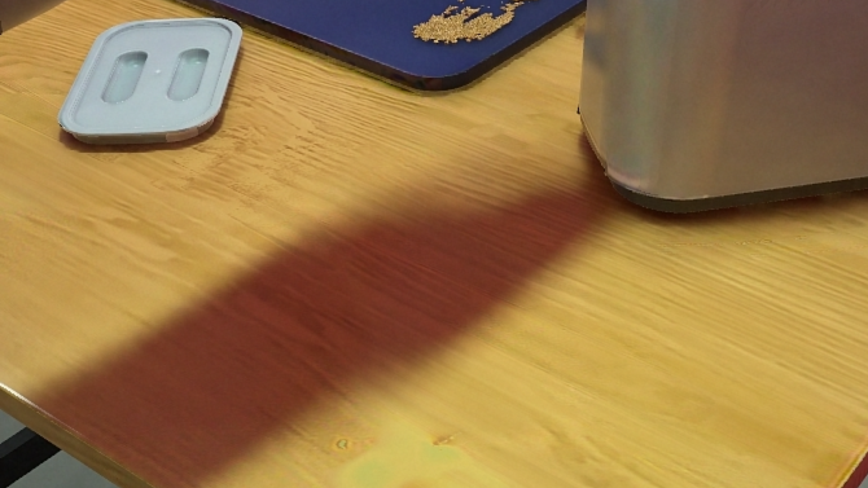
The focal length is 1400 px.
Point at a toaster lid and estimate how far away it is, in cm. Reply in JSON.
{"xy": [161, 64], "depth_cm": 93.9}
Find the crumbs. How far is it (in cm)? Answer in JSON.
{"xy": [438, 30], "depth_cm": 97.4}
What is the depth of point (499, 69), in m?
0.937
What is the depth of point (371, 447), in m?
0.641
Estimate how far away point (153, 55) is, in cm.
95.0
